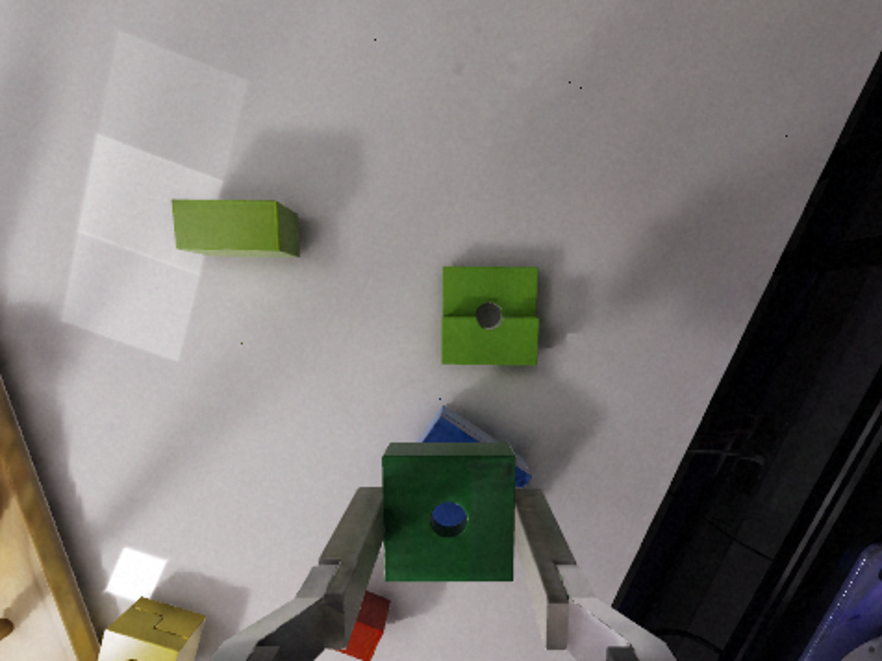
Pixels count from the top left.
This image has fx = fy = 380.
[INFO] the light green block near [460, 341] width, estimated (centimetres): 5.8
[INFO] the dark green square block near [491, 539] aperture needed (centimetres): 5.9
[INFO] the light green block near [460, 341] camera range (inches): 9.2
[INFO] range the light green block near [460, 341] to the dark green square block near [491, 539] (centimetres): 11.3
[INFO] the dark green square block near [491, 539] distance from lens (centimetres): 17.4
